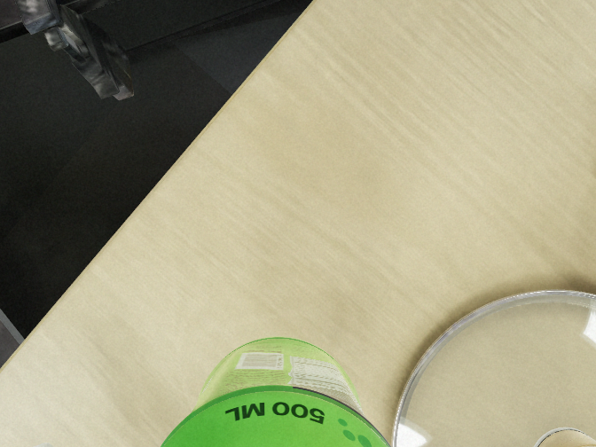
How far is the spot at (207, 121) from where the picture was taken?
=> 1.135 m.
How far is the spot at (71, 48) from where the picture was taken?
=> 0.397 m.
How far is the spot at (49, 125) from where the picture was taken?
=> 1.133 m.
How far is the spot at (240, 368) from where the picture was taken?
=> 0.213 m.
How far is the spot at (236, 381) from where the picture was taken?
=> 0.190 m.
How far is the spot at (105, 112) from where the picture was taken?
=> 1.134 m.
